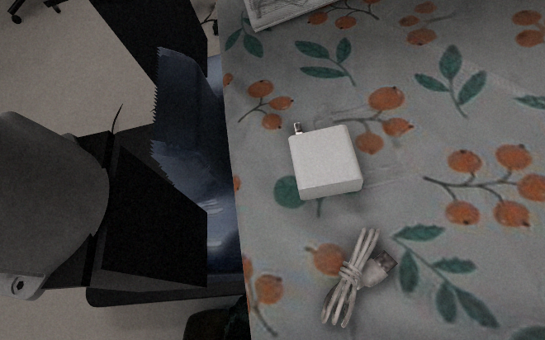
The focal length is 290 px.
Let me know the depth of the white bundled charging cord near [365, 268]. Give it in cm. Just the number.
22.1
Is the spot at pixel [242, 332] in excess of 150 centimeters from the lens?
no
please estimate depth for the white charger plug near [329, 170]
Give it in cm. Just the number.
23.6
